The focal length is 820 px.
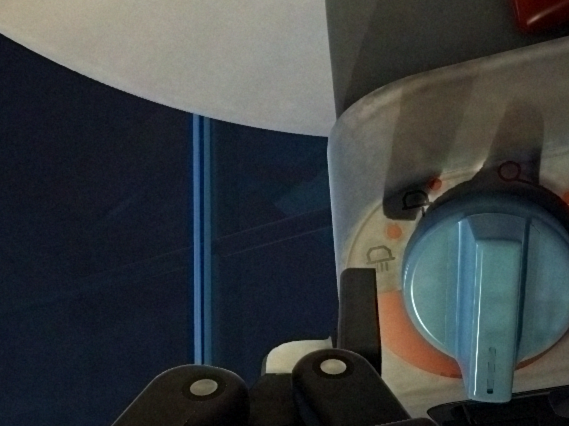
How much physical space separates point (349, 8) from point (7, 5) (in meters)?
0.419

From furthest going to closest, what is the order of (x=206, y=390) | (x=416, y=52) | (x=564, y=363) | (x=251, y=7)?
(x=251, y=7)
(x=416, y=52)
(x=564, y=363)
(x=206, y=390)

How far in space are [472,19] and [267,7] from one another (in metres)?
0.397

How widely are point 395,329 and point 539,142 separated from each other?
57 millimetres

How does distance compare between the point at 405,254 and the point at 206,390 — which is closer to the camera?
the point at 206,390

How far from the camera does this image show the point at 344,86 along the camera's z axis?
0.235 meters

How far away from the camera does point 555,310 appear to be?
0.180m

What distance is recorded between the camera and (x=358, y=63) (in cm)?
23.7

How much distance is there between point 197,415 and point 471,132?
103 mm

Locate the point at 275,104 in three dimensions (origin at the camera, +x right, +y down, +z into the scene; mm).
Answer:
(-8, -96, 720)

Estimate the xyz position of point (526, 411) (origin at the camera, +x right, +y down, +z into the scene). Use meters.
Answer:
(0.091, 0.075, 0.308)

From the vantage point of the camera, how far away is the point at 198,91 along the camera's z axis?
697 mm

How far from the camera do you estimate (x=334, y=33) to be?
0.245 m

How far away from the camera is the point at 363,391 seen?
11.3 centimetres

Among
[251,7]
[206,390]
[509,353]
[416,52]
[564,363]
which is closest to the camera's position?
[206,390]

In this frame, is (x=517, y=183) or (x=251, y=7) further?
(x=251, y=7)

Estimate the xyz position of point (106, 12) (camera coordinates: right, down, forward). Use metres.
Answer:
(-0.131, -0.148, 0.605)

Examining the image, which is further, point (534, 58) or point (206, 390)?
point (534, 58)

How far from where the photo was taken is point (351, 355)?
121 mm

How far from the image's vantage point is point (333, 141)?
0.211 meters

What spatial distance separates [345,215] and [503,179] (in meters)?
0.038

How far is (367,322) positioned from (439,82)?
3.06 inches

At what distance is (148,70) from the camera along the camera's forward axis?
668 mm
